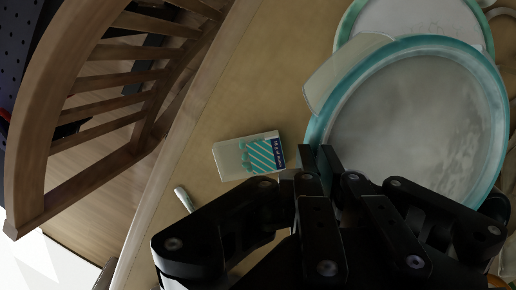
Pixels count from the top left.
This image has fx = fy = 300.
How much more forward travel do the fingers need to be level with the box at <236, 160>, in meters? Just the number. 0.132
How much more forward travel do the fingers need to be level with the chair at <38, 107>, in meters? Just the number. 0.073
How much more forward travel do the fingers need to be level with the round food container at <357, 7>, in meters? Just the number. 0.076
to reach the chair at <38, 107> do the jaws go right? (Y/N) N
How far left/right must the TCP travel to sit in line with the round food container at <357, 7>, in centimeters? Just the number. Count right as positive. 4.4
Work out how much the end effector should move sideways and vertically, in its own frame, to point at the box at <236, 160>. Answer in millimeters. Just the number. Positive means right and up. (-56, -63)
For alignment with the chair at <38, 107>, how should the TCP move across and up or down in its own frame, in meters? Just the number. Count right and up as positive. (-0.245, 0.017)
